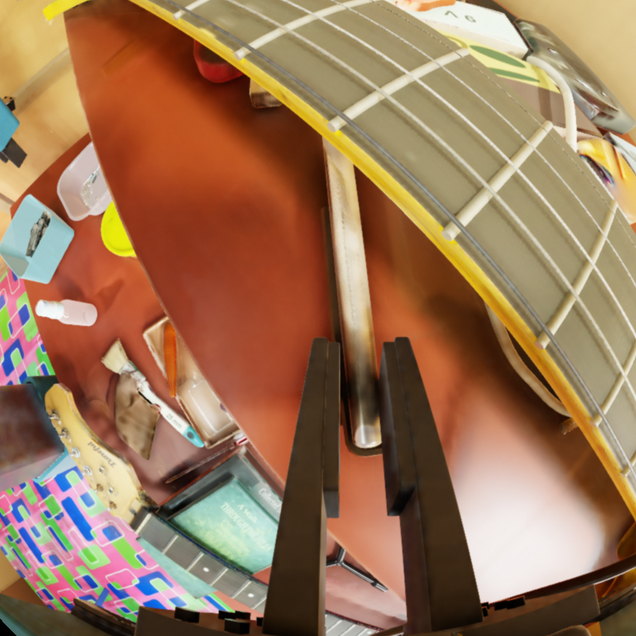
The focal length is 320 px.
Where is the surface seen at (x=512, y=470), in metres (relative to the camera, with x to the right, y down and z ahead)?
(0.078, 0.065, 0.106)

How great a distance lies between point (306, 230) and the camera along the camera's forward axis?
0.372 feet

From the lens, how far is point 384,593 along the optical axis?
34.4 centimetres

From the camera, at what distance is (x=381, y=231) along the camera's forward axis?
114 millimetres

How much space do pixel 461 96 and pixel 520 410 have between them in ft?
0.375

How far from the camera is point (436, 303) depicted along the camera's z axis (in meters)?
0.112

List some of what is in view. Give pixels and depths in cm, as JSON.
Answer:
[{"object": "paint brush", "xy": [116, 354], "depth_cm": 36.2}, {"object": "black book", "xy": [224, 470], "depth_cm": 33.0}, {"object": "translucent plastic tub", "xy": [86, 160], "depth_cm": 36.8}, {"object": "white cable", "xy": [571, 126], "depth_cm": 9.1}, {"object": "yellow electric guitar", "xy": [438, 112], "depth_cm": 4.9}]

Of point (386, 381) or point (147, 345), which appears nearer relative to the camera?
point (386, 381)

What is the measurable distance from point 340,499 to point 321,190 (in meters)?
0.115

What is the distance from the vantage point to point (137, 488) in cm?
29.9

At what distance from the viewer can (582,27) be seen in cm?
10.2

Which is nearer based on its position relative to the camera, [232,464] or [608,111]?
[608,111]

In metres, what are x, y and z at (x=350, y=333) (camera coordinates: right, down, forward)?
(0.009, 0.005, 0.093)

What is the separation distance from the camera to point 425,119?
0.049m

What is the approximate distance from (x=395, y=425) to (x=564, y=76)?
0.663ft

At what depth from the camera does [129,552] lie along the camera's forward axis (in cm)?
109.0

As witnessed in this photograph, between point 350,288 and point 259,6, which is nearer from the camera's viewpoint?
point 259,6

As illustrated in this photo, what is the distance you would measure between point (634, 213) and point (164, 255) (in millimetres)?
220
